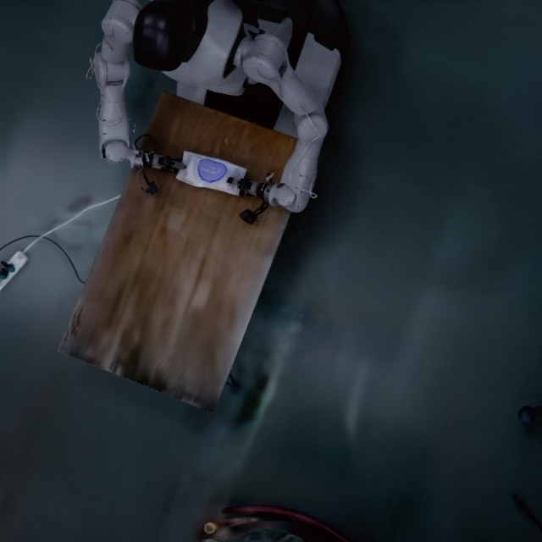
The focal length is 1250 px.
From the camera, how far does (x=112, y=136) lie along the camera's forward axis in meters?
4.364

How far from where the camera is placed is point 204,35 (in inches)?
151.48

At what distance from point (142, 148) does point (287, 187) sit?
55.7 cm

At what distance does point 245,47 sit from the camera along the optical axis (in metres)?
3.913

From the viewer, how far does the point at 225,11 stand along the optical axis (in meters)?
3.889

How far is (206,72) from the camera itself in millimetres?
3932

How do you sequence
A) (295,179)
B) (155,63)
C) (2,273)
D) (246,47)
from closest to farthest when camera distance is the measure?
(155,63) < (246,47) < (295,179) < (2,273)

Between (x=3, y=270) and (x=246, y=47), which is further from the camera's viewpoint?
(x=3, y=270)

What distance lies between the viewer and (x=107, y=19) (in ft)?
13.062

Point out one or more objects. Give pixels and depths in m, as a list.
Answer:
- white wet wipes pack [198, 168]: 4.434 m
- white power strip [9, 268]: 5.230 m

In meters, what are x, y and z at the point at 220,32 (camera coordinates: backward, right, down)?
(-3.857, -0.155, -0.733)

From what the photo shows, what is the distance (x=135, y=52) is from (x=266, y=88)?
1.329 meters

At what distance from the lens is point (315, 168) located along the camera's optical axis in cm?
419.6

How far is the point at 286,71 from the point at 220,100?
3.625ft

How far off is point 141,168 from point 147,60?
809 mm

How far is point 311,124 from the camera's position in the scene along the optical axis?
405.3 cm

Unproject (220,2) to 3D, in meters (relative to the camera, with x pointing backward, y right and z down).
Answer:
(-3.919, -0.157, -0.840)

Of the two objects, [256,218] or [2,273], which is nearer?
[256,218]
